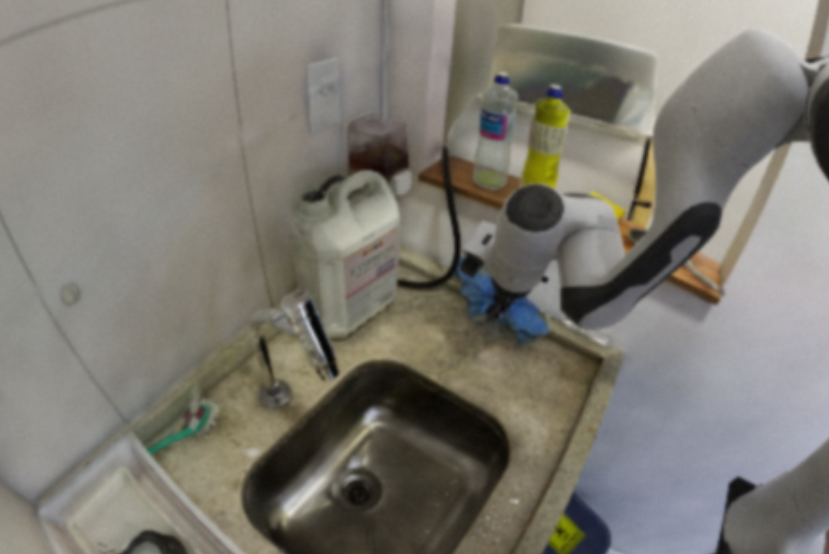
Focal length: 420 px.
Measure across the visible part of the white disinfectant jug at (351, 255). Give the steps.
Actual span ~ 18.2 cm
Edge pixels: (295, 264), (399, 249)
Span in the image = sqrt((399 - 295)**2 + (264 - 249)**2) = 105 px
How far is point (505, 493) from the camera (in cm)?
55.8
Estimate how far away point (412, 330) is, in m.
0.800
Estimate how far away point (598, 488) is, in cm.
98.5
